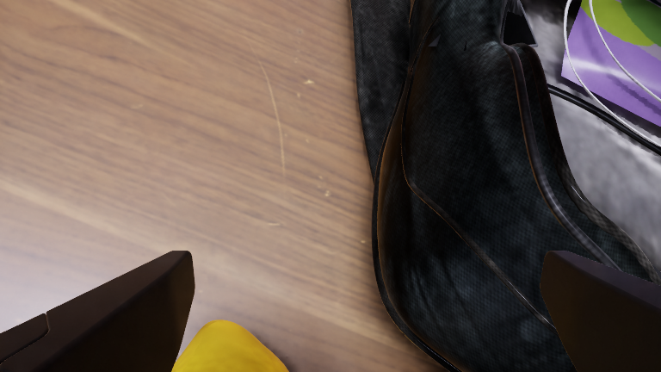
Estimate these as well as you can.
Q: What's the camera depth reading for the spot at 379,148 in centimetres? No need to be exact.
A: Somewhere near 28 cm.
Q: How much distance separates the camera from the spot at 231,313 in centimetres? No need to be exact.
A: It's about 24 cm away.
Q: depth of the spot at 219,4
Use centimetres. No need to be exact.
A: Close to 30 cm.
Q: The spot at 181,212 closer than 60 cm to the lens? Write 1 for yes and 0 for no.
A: 1
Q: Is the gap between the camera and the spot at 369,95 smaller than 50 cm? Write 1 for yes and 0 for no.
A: 1
